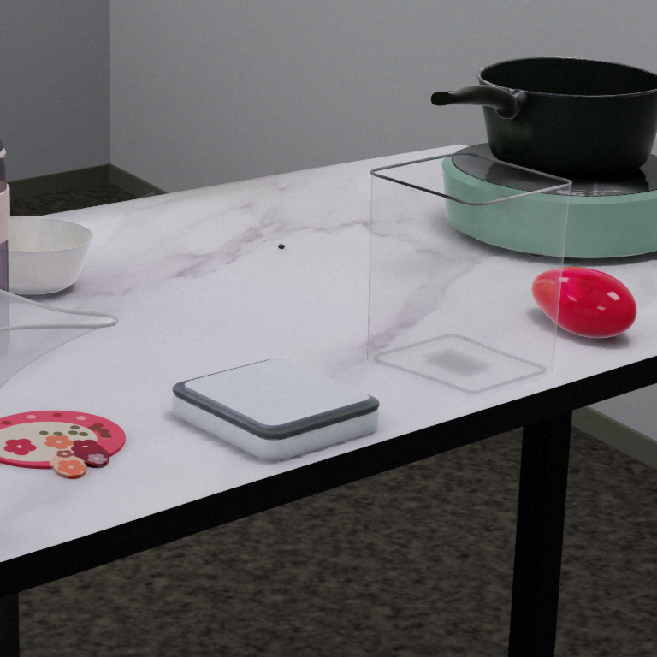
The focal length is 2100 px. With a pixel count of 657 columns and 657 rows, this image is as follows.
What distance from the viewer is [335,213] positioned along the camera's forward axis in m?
2.256

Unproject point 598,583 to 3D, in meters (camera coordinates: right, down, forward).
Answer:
(0.418, 0.396, 3.248)

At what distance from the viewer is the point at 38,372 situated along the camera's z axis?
175.9 cm

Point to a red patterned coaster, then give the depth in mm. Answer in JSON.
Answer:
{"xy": [79, 446], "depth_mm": 1597}

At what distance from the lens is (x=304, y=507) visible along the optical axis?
3.490m

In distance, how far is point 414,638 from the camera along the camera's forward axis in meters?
3.055

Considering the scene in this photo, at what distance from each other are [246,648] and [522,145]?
3.716 feet

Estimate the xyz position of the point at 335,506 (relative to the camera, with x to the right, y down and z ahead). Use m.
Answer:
(0.012, 0.296, 3.501)

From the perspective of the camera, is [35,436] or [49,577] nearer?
[49,577]

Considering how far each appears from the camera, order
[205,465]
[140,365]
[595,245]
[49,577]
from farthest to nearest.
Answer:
[595,245]
[140,365]
[205,465]
[49,577]

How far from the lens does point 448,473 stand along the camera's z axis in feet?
11.973

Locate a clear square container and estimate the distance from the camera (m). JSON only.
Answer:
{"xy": [433, 276], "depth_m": 1.727}

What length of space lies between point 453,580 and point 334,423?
65.52 inches

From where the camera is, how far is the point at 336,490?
3.563 meters

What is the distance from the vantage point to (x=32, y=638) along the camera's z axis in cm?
301.7

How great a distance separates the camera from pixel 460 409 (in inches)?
67.24

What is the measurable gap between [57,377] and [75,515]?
28.3 centimetres

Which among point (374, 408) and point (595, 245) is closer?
point (374, 408)

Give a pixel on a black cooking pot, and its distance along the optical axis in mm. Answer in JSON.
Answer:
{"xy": [531, 133], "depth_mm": 2120}

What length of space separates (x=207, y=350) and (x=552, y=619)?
0.889 meters
